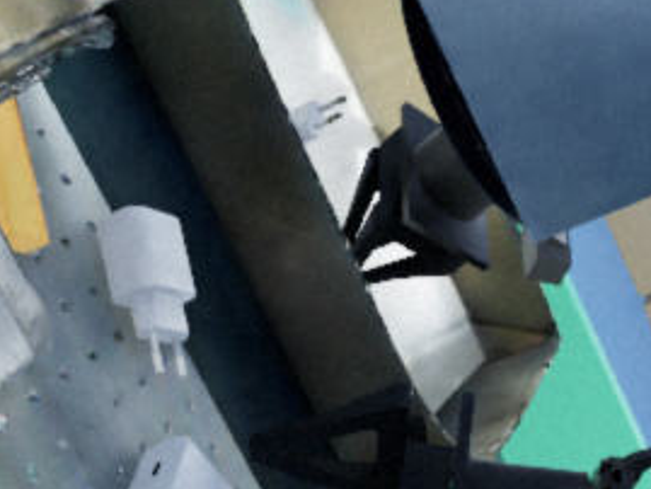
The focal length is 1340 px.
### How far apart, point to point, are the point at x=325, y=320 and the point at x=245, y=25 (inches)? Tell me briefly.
Close to 6.7 in.

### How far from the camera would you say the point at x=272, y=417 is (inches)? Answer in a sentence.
I'd say 29.5 in.

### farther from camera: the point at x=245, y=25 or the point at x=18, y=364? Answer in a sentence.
I think the point at x=245, y=25.

